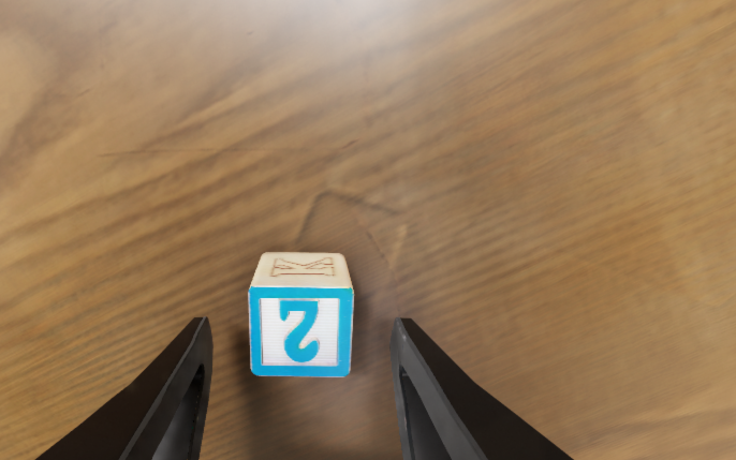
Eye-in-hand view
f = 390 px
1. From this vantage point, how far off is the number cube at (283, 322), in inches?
about 4.3 inches
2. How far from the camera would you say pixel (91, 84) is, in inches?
about 4.3 inches
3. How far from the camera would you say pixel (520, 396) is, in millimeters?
about 164 millimeters
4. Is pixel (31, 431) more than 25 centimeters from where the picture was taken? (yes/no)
no
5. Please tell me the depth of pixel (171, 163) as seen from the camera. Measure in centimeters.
about 12.0 centimeters
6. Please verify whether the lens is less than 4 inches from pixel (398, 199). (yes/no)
no
